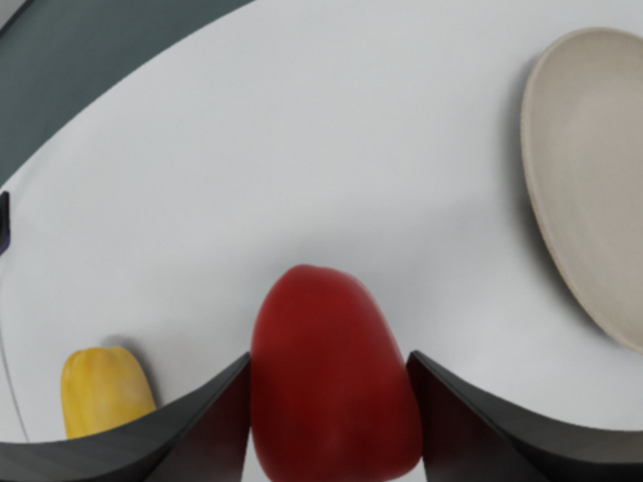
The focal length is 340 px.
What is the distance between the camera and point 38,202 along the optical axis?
10.66 inches

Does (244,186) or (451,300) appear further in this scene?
(244,186)

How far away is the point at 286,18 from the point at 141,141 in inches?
6.00

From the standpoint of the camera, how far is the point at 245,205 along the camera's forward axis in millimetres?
213

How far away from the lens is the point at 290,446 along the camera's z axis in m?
0.088

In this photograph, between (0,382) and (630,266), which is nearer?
(630,266)

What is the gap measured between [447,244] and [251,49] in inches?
7.91

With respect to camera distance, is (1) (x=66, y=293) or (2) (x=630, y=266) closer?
(2) (x=630, y=266)

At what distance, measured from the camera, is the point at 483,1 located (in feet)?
0.652

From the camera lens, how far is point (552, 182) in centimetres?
16.7

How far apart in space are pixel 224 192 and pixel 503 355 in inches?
7.78

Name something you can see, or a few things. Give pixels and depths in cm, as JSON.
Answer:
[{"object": "red pepper", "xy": [313, 425], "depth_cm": 8.7}]

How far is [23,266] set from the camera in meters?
0.265

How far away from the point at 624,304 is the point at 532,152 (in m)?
0.109

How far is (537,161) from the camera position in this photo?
0.166 m

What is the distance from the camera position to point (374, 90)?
20.6cm

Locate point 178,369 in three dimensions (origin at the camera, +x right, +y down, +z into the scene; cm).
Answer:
(-9.7, 8.7, 20.7)

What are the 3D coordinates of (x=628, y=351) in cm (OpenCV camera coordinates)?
(19.2, 6.9, 14.6)
